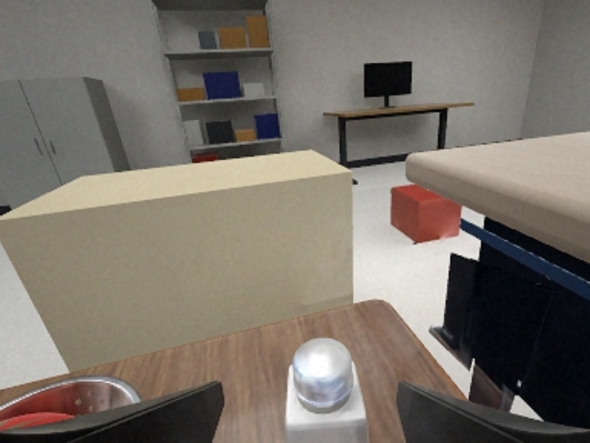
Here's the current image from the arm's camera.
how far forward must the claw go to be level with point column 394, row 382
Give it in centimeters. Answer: 5.5 cm
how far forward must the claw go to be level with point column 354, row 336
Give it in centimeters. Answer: 9.6 cm
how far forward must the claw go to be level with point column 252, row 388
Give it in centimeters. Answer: 5.6 cm
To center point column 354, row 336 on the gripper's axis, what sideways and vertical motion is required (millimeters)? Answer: 29 mm to the right, 60 mm down
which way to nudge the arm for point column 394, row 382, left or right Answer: right
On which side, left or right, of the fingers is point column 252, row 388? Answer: left
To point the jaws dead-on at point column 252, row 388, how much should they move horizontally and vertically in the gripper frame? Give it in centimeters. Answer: 3.9 cm to the left, 6.6 cm down
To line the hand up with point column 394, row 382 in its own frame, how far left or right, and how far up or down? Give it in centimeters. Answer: 5.0 cm to the right, 6.0 cm down
